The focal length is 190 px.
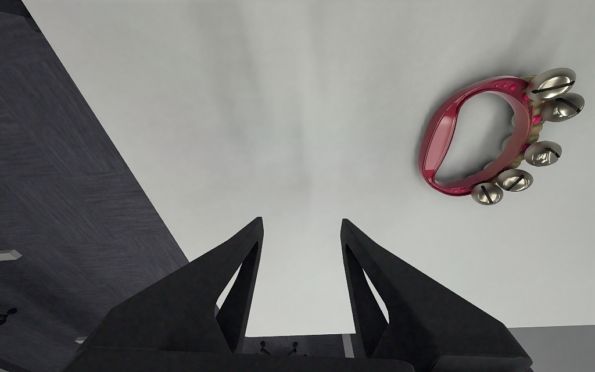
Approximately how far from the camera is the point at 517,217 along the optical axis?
21.8cm

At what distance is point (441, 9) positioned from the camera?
0.129m

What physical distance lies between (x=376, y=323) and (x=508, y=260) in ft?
1.020

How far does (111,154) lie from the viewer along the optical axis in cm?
98.5

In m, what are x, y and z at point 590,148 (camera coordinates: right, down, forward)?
(0.276, -0.035, 0.175)

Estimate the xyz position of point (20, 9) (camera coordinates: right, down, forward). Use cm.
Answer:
(-66.5, -42.4, 44.5)

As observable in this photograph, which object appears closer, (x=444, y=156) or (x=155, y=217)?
(x=444, y=156)

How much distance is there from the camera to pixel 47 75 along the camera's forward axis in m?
0.805

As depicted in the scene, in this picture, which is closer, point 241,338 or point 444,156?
point 241,338

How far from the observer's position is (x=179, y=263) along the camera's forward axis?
1.430 m

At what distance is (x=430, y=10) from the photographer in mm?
129

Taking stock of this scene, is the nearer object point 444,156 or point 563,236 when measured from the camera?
point 444,156

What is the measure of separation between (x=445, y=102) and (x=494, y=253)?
234 mm

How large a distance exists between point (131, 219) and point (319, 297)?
1438 millimetres

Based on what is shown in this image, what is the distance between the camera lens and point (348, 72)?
14.9 centimetres

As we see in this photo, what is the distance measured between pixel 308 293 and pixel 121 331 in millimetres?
308

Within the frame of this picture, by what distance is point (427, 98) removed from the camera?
0.157 metres
